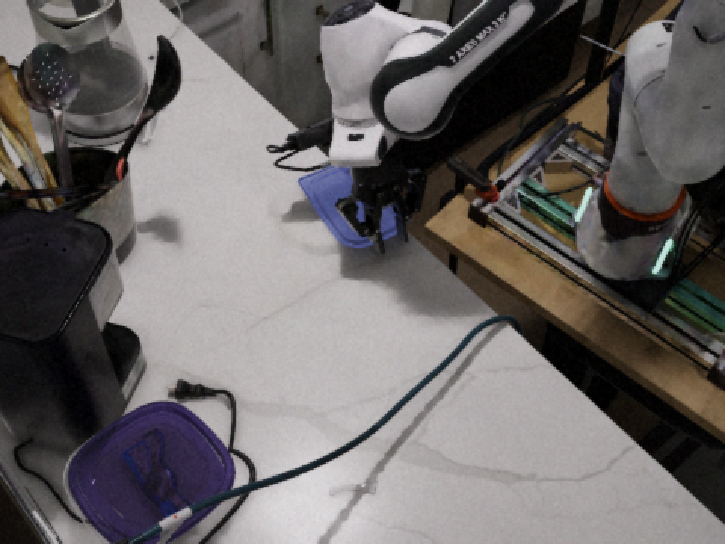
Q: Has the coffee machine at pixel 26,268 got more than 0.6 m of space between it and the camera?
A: yes
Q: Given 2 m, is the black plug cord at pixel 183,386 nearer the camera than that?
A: yes
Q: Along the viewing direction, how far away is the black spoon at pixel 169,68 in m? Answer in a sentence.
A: By my estimate, the black spoon at pixel 169,68 is 1.25 m from the camera.
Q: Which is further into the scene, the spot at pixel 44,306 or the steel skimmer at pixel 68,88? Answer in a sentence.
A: Comparing the steel skimmer at pixel 68,88 and the spot at pixel 44,306, the more distant object is the steel skimmer at pixel 68,88.
